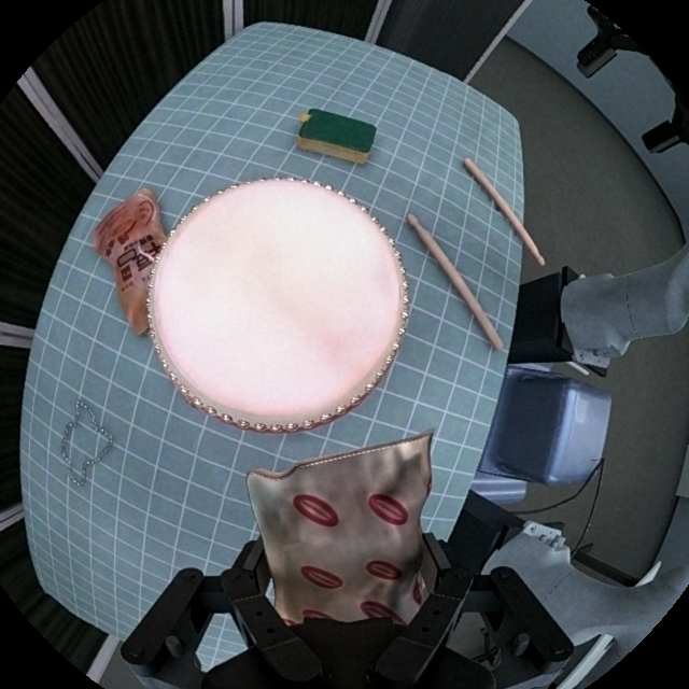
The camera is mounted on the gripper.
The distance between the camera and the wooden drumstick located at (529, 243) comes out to 41.5 centimeters.
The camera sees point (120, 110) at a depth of 38.8 centimeters.
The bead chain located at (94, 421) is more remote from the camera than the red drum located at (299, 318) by 6.1 centimeters.
